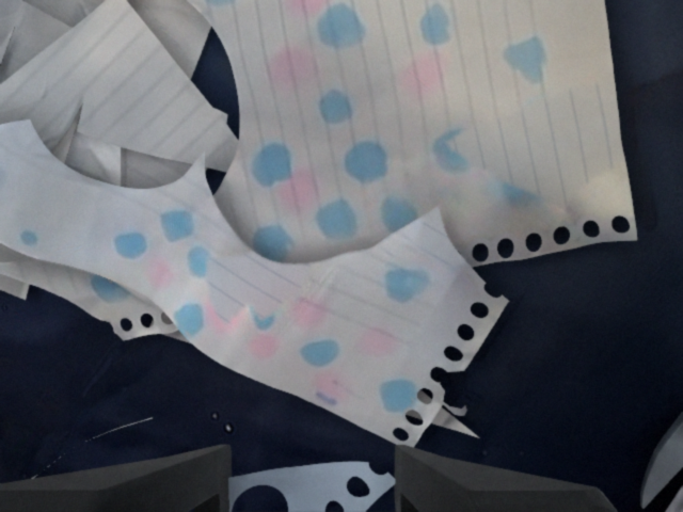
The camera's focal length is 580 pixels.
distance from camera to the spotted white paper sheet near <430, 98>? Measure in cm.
18.5 cm
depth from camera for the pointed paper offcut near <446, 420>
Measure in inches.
7.8 in
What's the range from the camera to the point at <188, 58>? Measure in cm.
19.3 cm
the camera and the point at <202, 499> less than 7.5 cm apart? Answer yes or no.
no
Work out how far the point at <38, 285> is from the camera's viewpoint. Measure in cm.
20.2 cm
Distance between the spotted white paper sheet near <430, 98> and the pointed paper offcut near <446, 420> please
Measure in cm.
10.8 cm
